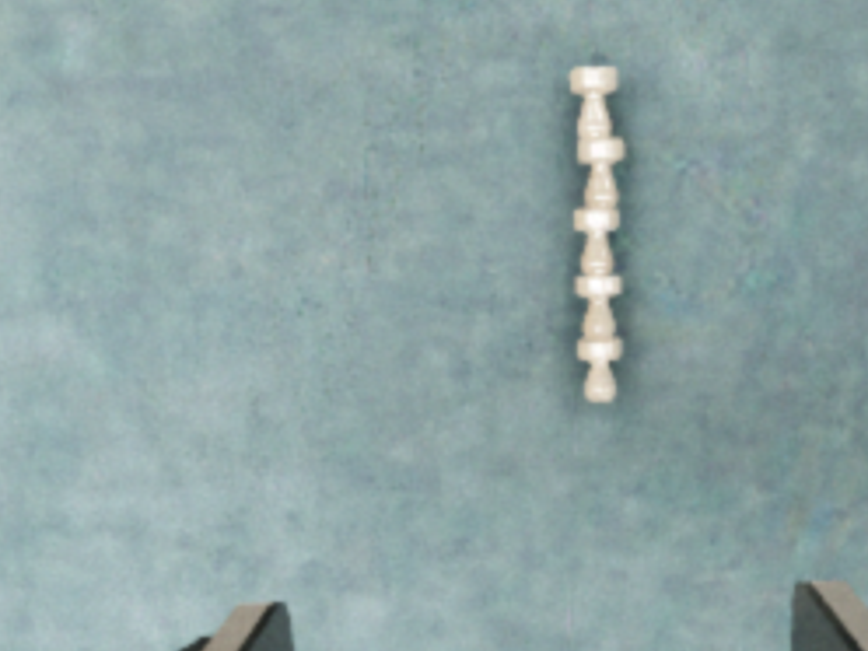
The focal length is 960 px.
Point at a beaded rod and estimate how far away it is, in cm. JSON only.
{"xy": [593, 344], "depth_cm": 24.7}
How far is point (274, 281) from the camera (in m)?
0.257
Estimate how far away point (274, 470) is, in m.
0.272
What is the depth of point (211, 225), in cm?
25.4
